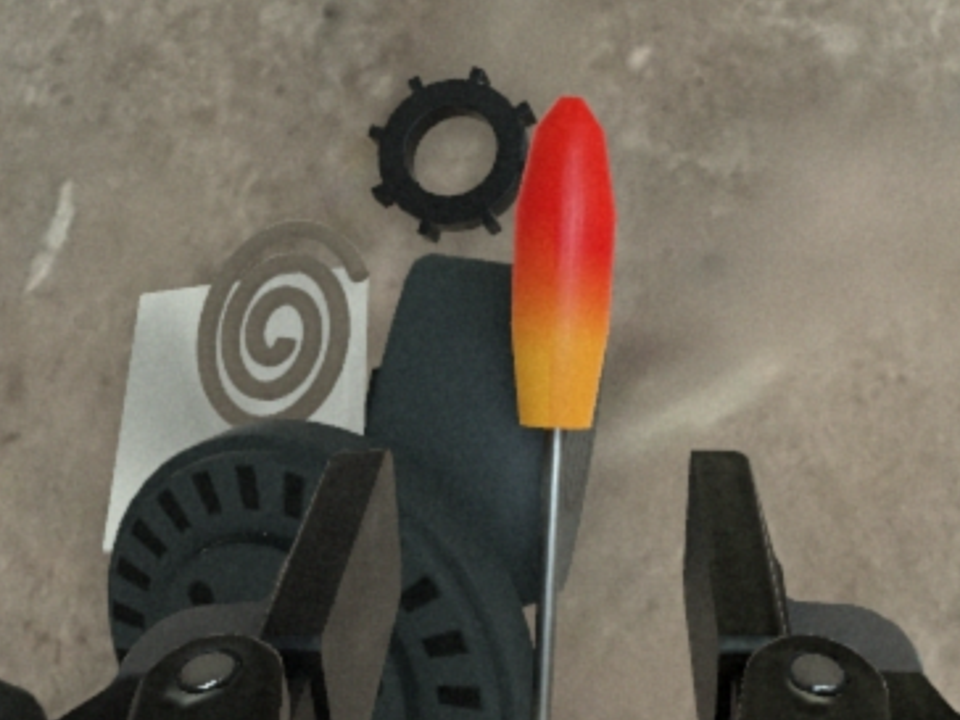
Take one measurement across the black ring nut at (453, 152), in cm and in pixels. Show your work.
Actual span ≈ 4.6 cm
Opposite edges: (409, 215), (498, 89)
Span in the image = √((498 - 409)² + (215 - 89)²) = 154 px
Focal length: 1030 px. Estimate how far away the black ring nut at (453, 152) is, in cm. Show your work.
Depth = focal length · actual span / span in the image = 1030 · 4.6 / 154 = 30.8 cm
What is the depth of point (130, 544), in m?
0.262
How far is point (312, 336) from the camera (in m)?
0.273
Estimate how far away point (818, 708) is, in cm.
8.1
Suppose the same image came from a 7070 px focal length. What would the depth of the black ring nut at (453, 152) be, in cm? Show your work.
Depth = focal length · actual span / span in the image = 7070 · 4.6 / 154 = 211.2 cm
